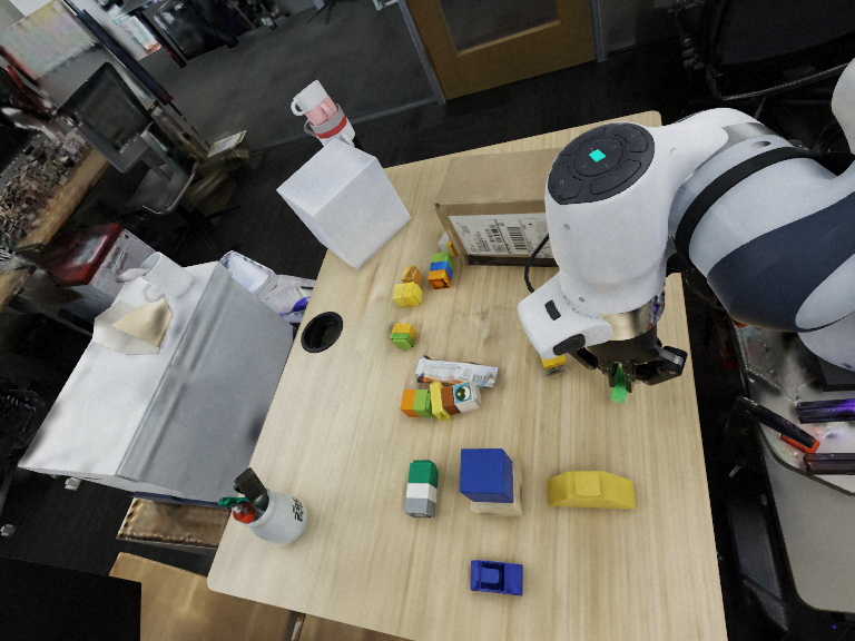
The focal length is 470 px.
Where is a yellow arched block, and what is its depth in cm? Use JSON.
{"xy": [592, 485], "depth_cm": 53.5}
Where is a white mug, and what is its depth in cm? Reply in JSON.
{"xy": [178, 278], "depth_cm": 105.2}
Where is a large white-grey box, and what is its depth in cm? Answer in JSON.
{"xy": [102, 416], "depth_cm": 95.4}
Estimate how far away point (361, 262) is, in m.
0.956
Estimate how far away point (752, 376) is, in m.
0.694
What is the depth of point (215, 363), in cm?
105.5
